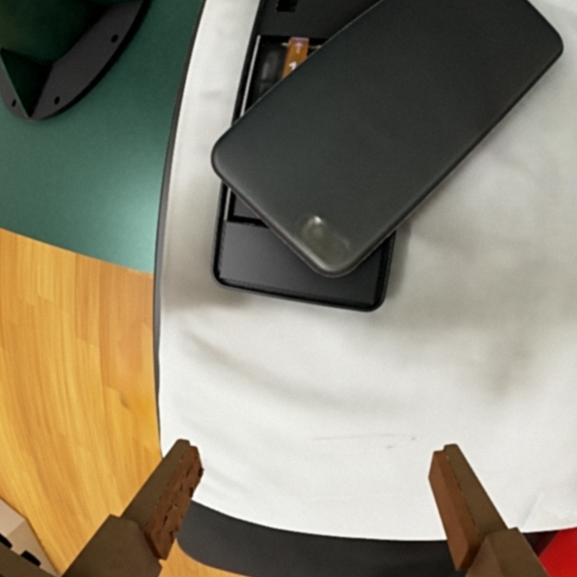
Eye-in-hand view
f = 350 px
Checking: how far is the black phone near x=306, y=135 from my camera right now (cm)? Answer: roughly 12.9 cm
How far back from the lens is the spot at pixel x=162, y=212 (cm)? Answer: roughly 18.0 cm
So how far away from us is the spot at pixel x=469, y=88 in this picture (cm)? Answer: roughly 11.7 cm
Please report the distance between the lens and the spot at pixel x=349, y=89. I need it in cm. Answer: roughly 12.2 cm
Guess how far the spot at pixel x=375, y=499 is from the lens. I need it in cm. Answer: roughly 19.6 cm
